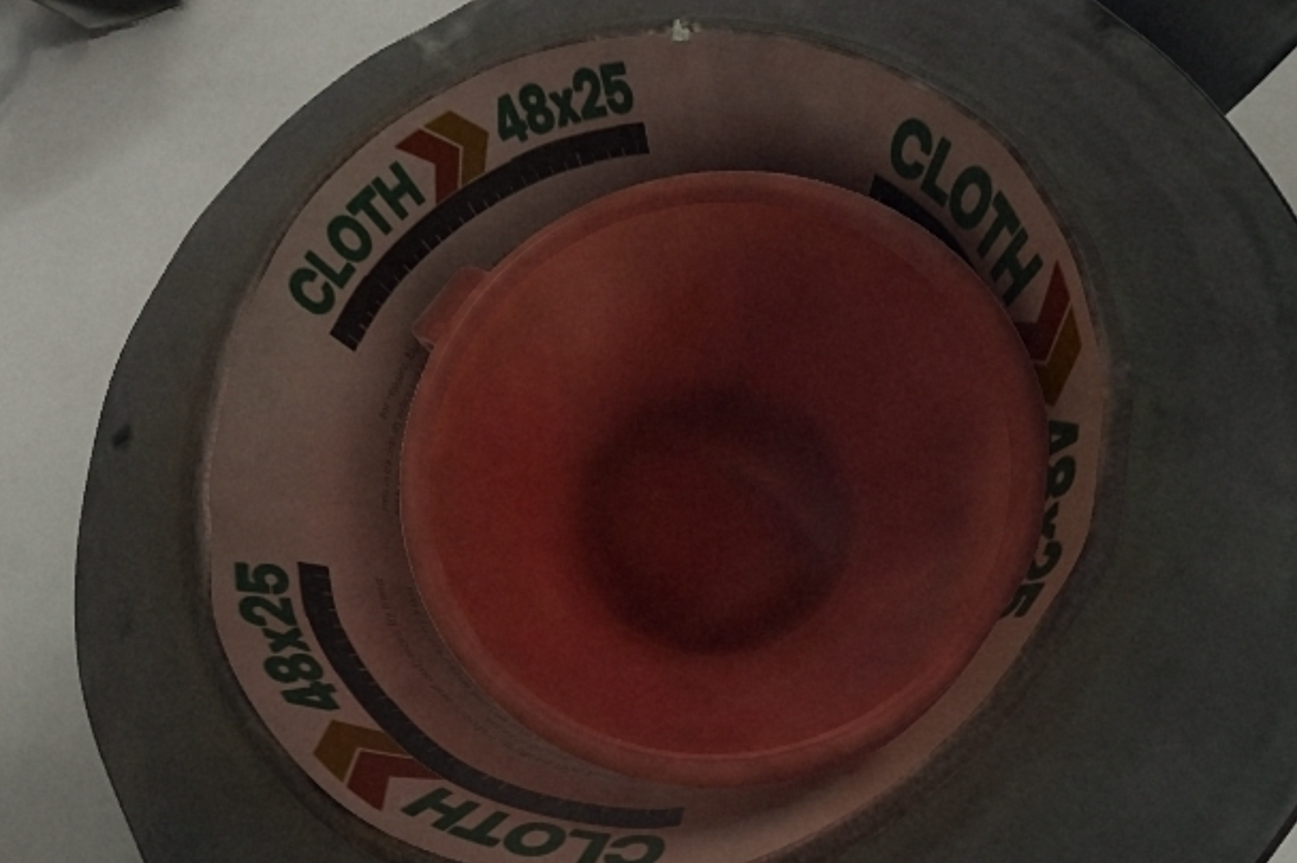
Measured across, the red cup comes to 5.7 centimetres.
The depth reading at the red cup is 8.1 centimetres.
